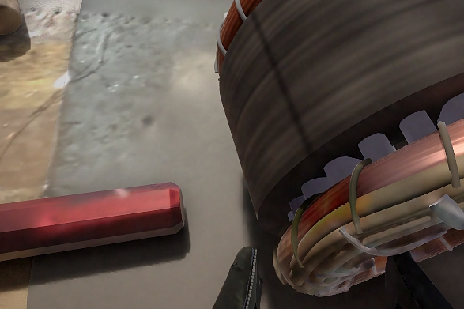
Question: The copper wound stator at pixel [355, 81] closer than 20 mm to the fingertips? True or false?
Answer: false

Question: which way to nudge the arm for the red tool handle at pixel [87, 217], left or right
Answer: Left, judging by the image.

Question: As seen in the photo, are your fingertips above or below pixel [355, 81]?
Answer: In the photo, the fingertips are below pixel [355, 81].

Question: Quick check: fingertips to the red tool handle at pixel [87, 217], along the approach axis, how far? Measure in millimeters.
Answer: Roughly 26 mm.

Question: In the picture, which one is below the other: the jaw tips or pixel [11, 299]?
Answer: In the picture, pixel [11, 299] is below the jaw tips.

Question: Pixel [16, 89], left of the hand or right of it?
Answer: Left for pixel [16, 89].

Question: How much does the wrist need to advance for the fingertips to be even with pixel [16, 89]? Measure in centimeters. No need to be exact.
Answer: It's 10 cm.

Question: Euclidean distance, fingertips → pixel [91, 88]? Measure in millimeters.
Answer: That's about 151 mm.

